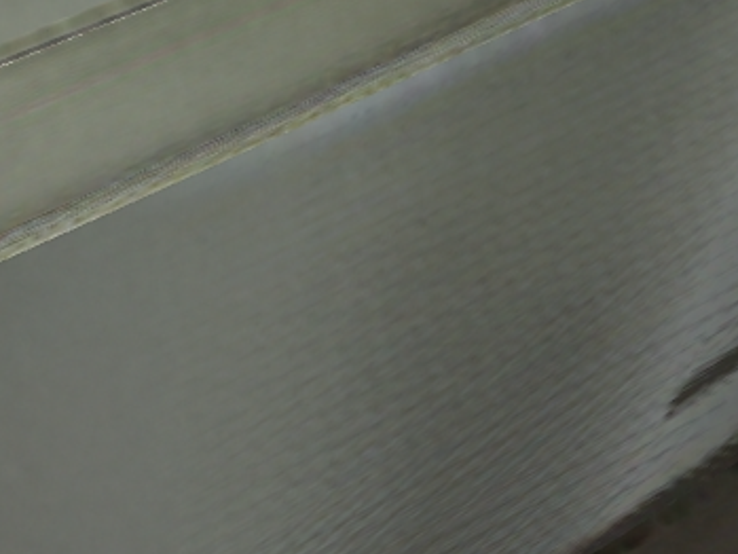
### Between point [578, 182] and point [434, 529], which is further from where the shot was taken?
point [434, 529]

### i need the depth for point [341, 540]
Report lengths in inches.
roughly 38.5 in

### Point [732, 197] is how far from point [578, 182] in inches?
roughly 6.8 in

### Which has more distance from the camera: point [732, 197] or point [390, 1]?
point [732, 197]

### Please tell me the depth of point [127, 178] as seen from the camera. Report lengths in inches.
roughly 24.2 in

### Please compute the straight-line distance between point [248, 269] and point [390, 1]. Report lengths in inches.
roughly 5.5 in

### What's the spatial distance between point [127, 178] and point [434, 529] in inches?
roughly 19.8 in

